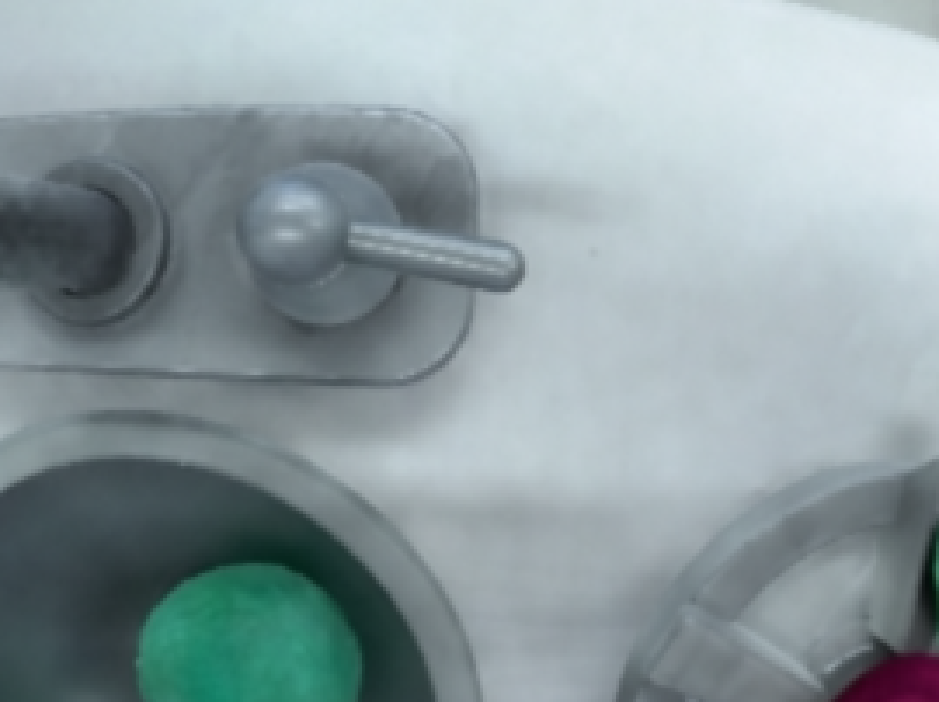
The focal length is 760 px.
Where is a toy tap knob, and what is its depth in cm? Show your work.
Location: (297, 251)
Edge pixels: (240, 243), (511, 243)
Apparent size = 511 - 240 = 271 px
Real size ≈ 3.6 cm
Depth = focal length · real size / apparent size = 760 · 3.6 / 271 = 10.1 cm
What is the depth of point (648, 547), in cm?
16.8
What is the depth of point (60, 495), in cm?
20.2
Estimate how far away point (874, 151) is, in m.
0.156
